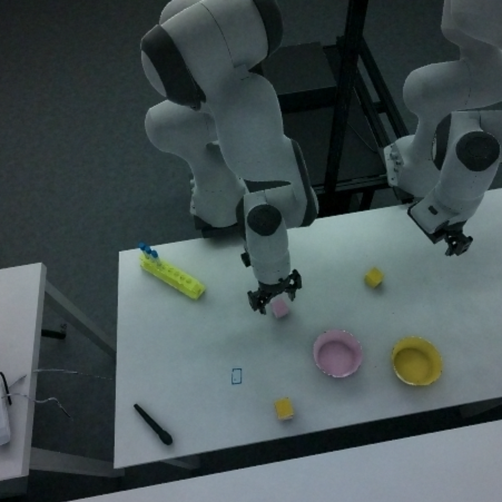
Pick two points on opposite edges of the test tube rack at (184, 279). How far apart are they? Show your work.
True size ≈ 20.3 cm
Opposite edges: (140, 256), (201, 293)
Apparent size = sqrt((201 - 140)^2 + (293 - 256)^2) = 71 px
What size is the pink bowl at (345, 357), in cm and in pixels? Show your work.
True size ≈ 11.5 cm
Opposite edges: (327, 331), (348, 374)
Apparent size = sqrt((348 - 327)^2 + (374 - 331)^2) = 48 px
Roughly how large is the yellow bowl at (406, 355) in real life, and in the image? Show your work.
True size ≈ 11.4 cm
Opposite edges: (392, 360), (441, 360)
Apparent size = 441 - 392 = 49 px
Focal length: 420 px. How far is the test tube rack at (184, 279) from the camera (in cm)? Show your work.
Depth = focal length * true size / apparent size = 420 * 20.3 / 71 = 120.1 cm
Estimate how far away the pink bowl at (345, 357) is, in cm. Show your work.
Depth = focal length * true size / apparent size = 420 * 11.5 / 48 = 100.6 cm
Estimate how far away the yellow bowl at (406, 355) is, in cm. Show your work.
Depth = focal length * true size / apparent size = 420 * 11.4 / 49 = 97.7 cm
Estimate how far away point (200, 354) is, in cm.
108.0
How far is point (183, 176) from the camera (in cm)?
236.1
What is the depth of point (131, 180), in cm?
236.4
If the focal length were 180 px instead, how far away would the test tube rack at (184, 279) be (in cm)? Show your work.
Depth = focal length * true size / apparent size = 180 * 20.3 / 71 = 51.5 cm
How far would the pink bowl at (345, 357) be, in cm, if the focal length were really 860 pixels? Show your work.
Depth = focal length * true size / apparent size = 860 * 11.5 / 48 = 206.0 cm
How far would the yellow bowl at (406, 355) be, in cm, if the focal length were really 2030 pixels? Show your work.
Depth = focal length * true size / apparent size = 2030 * 11.4 / 49 = 472.3 cm
